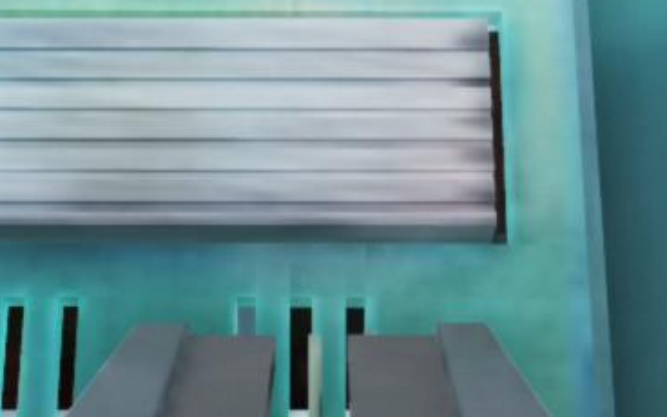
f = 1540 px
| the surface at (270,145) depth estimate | 156 mm. |
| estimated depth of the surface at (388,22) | 160 mm. |
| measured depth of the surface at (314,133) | 155 mm. |
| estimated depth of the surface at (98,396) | 113 mm. |
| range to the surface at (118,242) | 156 mm. |
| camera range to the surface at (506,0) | 164 mm. |
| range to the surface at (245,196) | 153 mm. |
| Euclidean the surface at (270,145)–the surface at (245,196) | 6 mm. |
